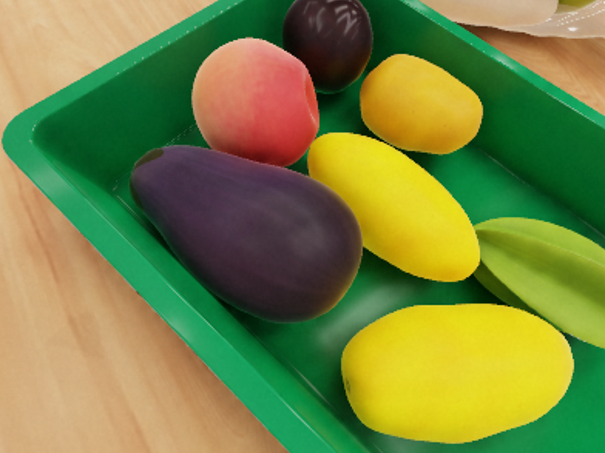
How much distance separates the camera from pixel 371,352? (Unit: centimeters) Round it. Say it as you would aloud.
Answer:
thirteen centimetres
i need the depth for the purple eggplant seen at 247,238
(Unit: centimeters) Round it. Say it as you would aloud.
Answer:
eleven centimetres
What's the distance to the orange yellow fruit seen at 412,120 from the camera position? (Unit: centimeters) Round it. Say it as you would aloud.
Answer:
eighteen centimetres
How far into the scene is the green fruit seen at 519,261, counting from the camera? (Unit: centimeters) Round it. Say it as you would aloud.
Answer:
sixteen centimetres
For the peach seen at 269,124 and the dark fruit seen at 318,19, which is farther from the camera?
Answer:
the dark fruit
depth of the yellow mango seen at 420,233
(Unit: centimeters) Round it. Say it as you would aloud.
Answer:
fifteen centimetres
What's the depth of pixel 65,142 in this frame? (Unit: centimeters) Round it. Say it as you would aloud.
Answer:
sixteen centimetres
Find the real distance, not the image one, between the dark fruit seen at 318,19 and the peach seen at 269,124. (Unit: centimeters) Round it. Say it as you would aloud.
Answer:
nine centimetres
